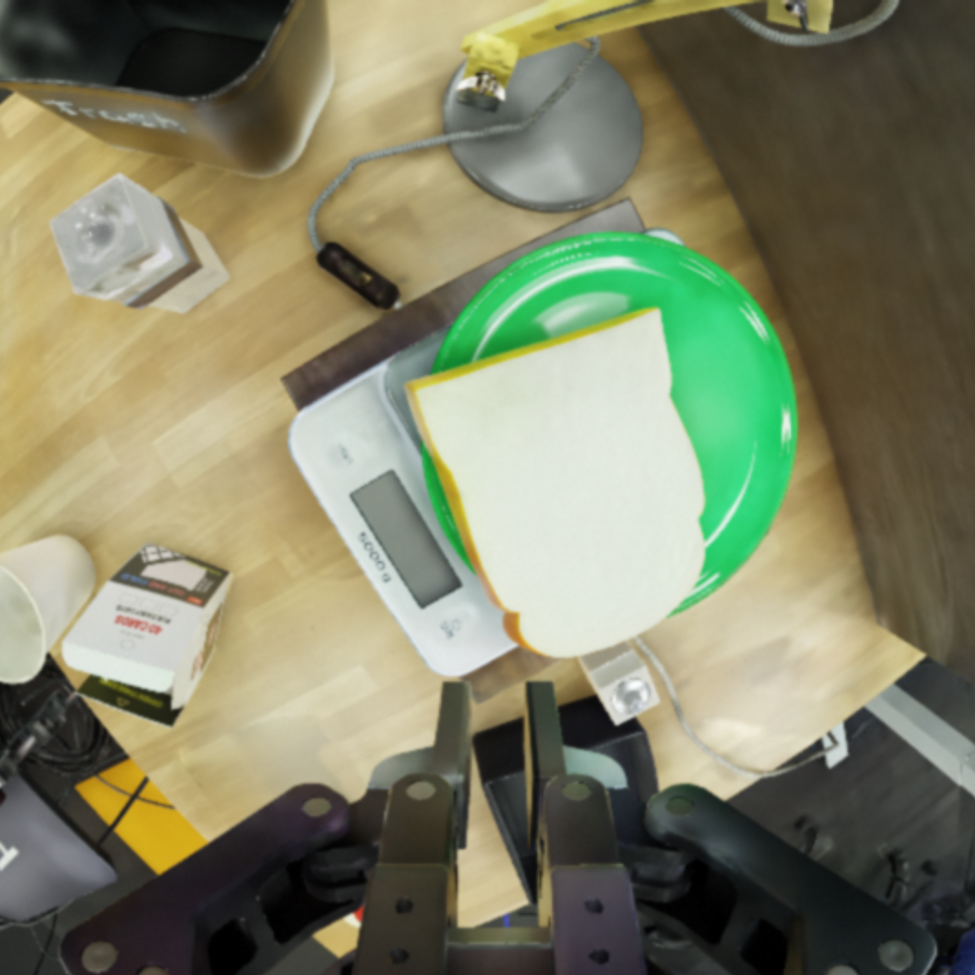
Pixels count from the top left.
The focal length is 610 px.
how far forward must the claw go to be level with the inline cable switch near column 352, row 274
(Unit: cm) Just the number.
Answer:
27.3
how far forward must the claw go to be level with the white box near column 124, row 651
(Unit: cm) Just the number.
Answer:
13.0
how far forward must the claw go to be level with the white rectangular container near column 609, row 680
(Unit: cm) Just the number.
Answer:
23.5
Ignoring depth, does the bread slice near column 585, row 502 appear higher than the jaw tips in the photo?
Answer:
yes
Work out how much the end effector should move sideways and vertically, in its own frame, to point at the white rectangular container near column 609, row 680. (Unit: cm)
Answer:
8.0 right / 13.5 down
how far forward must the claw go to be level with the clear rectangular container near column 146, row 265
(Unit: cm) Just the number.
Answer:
14.9
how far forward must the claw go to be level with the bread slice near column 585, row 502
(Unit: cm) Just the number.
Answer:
10.3
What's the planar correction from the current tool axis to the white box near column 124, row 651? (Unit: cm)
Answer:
20.8 left / 6.3 down
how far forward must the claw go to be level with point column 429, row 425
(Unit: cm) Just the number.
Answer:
9.0
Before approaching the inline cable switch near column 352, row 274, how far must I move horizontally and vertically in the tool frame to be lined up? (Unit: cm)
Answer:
9.4 left / 13.9 up
